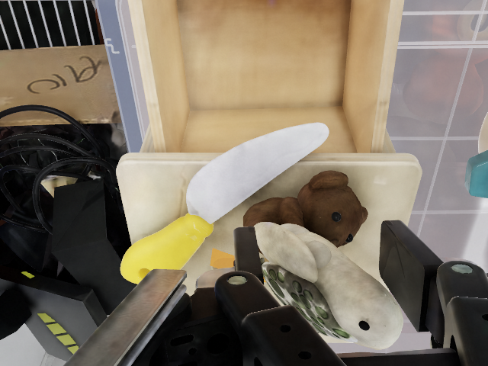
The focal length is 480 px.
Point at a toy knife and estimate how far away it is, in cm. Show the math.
Pixel: (177, 242)
Edge pixels: (198, 171), (231, 209)
Size in pixels = sqrt((231 - 198)^2 + (209 - 171)^2) = 50 px
Physical size: about 2.6 cm
Depth = focal length * physical size / size in pixels = 480 * 2.6 / 50 = 25.0 cm
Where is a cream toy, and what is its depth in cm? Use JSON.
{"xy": [361, 301], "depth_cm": 16.2}
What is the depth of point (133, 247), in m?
0.250
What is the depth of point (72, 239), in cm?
49.4
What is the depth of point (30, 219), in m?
0.548
